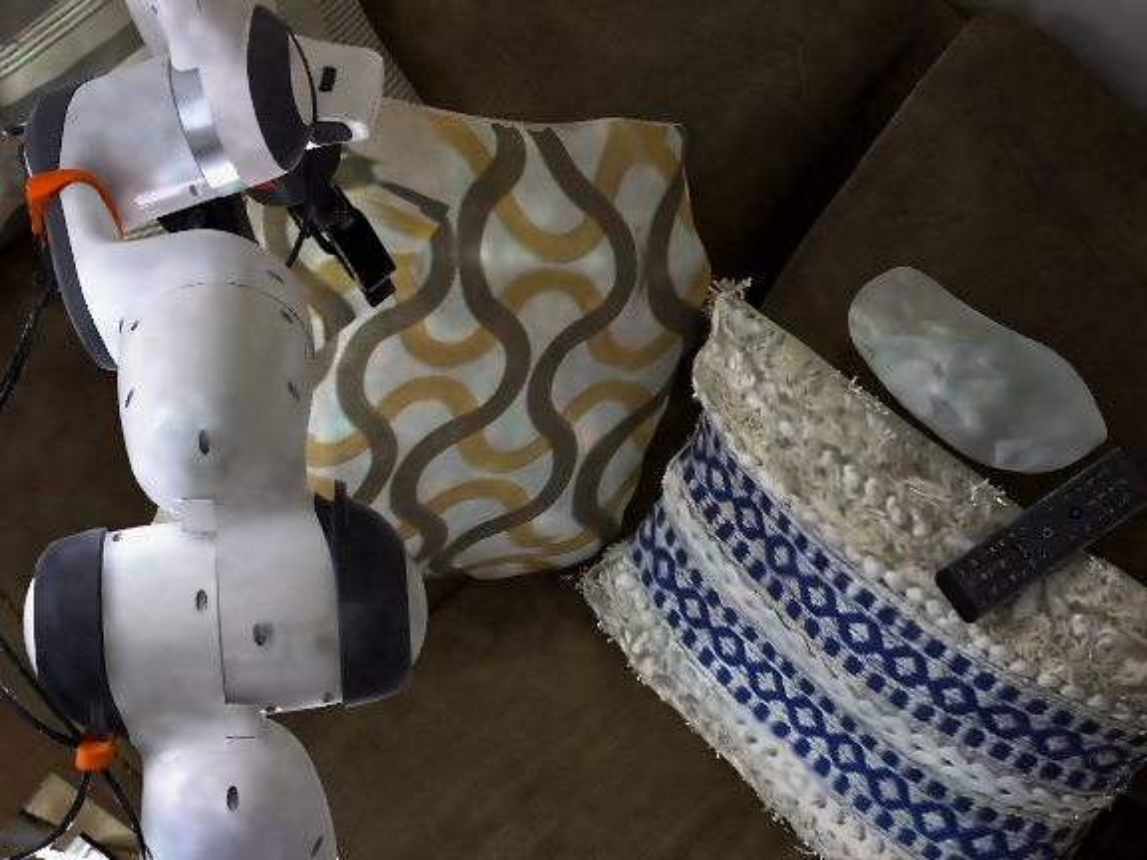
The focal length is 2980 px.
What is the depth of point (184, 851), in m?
1.59
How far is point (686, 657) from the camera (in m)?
2.47
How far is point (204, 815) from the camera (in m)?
1.57
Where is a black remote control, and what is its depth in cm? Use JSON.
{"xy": [1126, 476], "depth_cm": 222.1}
